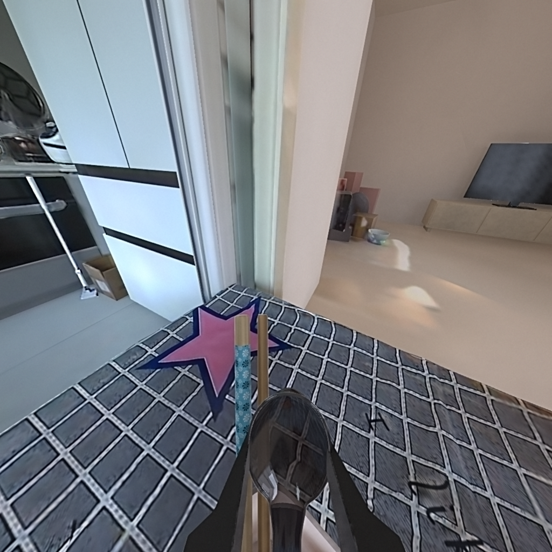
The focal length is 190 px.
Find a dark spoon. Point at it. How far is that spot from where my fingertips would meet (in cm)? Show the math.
Where the fingertips would meet: pixel (286, 432), depth ≈ 8.5 cm
Dark spoon: pixel (277, 427), depth ≈ 8.3 cm
Ahead = object depth − fingertip depth = 8.3 − 8.5 = -0.2 cm
Right of the fingertips ≈ -0.4 cm
Down from the fingertips ≈ -0.4 cm
Distance = √(ahead² + right² + down²) = √((-0.2)² + (-0.4)² + (-0.4)²) = 0.6 cm
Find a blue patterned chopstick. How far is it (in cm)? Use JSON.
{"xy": [243, 391], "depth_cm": 10.5}
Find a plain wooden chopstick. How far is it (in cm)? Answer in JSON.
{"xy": [263, 349], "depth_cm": 11.2}
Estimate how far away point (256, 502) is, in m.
0.115
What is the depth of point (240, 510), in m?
0.057
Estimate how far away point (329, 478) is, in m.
0.070
